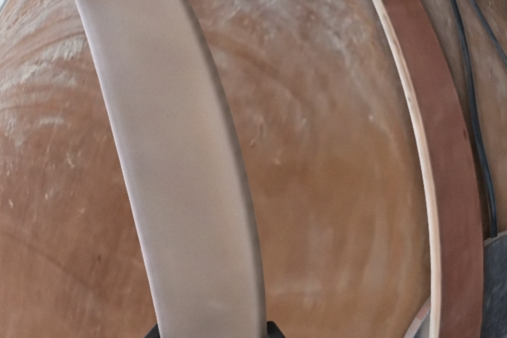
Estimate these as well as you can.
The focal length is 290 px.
With respect to the gripper, is the reddish-brown wood strip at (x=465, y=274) located on the left or on the right?
Right.

Please report the distance between the fingertips and the black power cable at (x=486, y=176).
25.7 cm.

Is the gripper going to be short of the reddish-brown wood strip even after moving 12 cm in the direction it points? Write 1 for yes and 0 for no.
0

